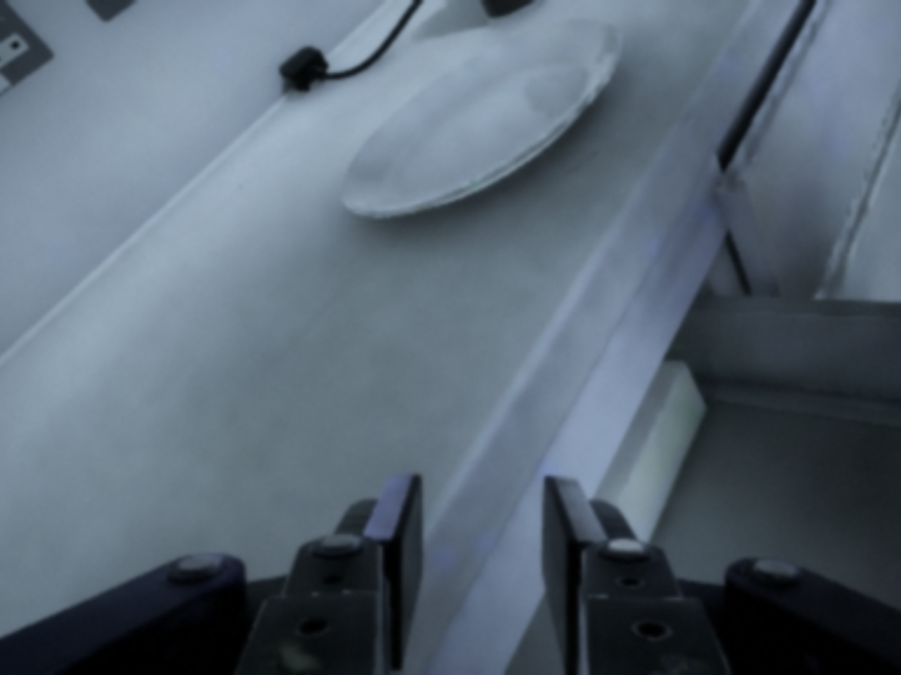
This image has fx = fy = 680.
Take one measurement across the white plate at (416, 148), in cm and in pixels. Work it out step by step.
Real size ≈ 18.4 cm
Opposite edges: (349, 208), (616, 30)
Size in the image = sqrt((616 - 349)^2 + (208 - 30)^2) = 321 px
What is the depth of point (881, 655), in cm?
7.1
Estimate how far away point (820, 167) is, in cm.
46.8
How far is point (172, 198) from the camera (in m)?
0.713
